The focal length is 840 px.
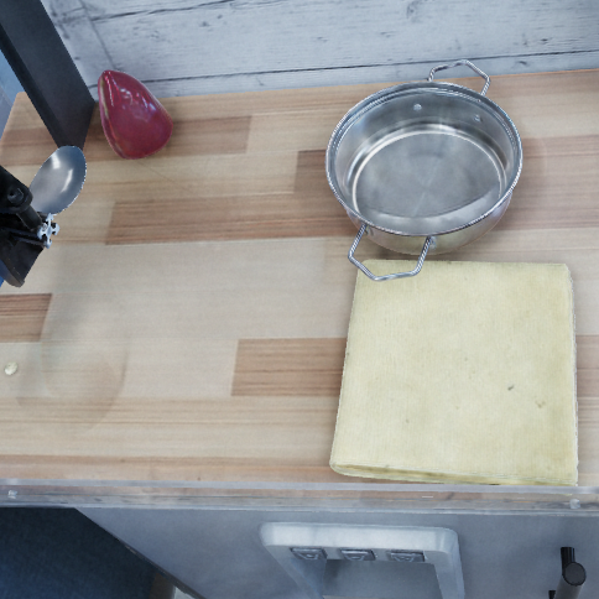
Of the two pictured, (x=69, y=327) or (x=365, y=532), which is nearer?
(x=69, y=327)

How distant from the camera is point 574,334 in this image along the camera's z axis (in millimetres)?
379

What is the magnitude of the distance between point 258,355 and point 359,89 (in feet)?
0.581

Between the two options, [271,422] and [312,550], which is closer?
[271,422]

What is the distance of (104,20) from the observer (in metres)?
0.462

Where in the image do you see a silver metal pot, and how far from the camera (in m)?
(391, 182), 0.444 m

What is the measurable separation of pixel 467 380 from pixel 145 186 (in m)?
0.218

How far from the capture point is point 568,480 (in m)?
0.344

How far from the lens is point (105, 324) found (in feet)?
1.424

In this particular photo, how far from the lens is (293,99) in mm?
490

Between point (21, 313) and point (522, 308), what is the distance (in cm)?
25.8

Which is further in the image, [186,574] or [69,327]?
[186,574]

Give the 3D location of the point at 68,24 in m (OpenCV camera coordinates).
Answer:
(-0.129, -0.154, 0.467)

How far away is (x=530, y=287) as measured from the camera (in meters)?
0.390

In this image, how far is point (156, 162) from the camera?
0.485 m

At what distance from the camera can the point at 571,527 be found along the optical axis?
450mm

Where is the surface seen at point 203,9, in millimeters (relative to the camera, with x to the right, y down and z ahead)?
(-52, -157, 448)

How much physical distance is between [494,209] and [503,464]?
0.117 meters
